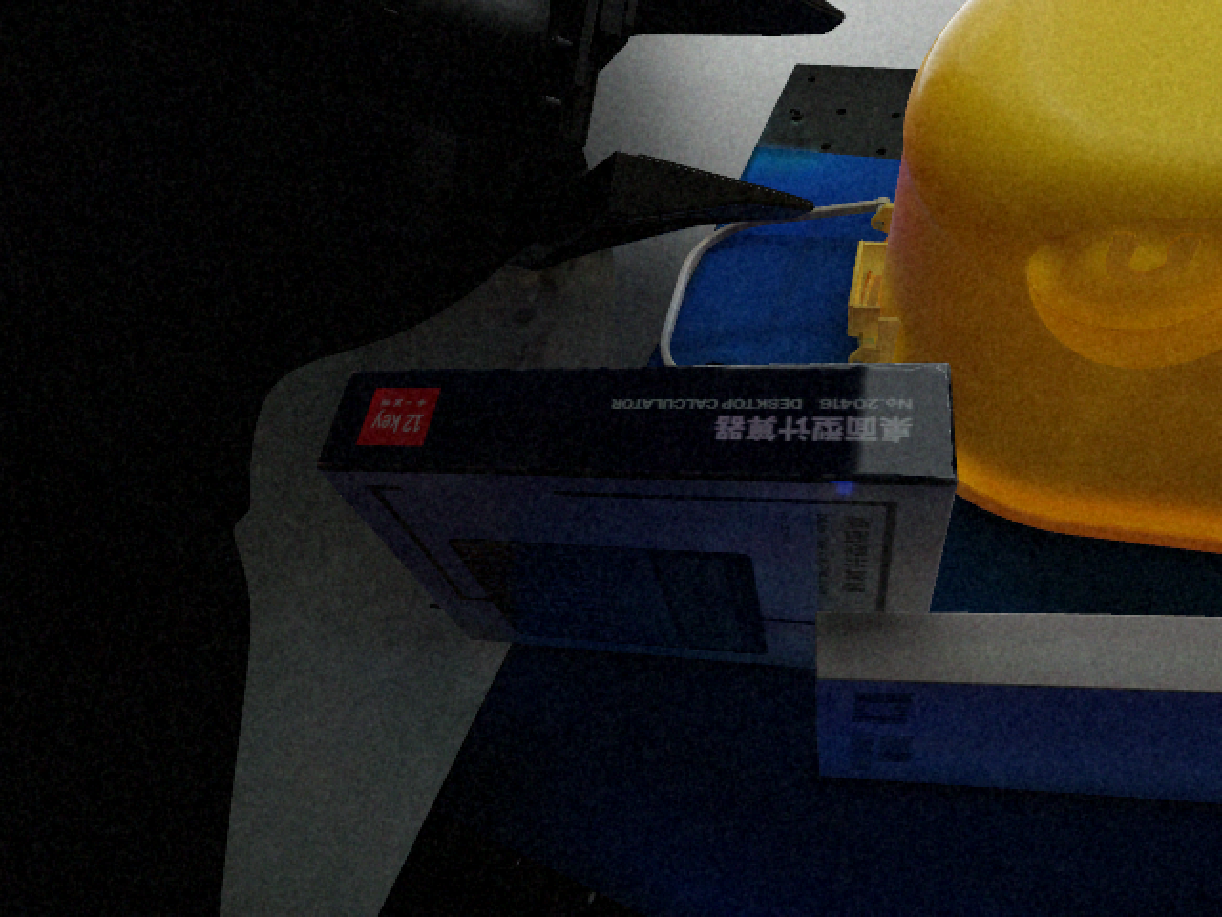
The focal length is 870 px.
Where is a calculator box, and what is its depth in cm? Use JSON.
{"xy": [466, 505], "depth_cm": 25.9}
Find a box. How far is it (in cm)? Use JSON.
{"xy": [1165, 692], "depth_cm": 20.2}
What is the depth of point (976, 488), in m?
0.344
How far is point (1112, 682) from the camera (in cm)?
20.5
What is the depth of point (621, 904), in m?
0.298
